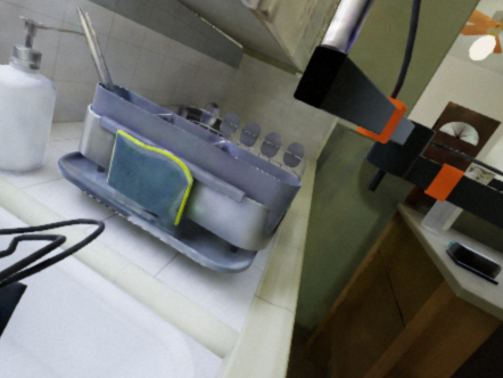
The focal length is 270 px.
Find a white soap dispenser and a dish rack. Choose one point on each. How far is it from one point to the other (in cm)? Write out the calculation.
White soap dispenser: at (9, 117), depth ≈ 34.2 cm
Dish rack: at (225, 222), depth ≈ 32.9 cm
Difference in the image plane ≈ 30.4 cm
Depth difference = 34.2 - 32.9 = 1.3 cm
Straight-line distance = √(difference in the image plane² + depth difference²) = √(30.4² + 1.3²) = 30.4 cm
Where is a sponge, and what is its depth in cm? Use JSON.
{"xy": [165, 185], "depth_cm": 33.1}
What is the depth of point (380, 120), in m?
0.203
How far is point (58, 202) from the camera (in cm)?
36.0
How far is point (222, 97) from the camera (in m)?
1.348
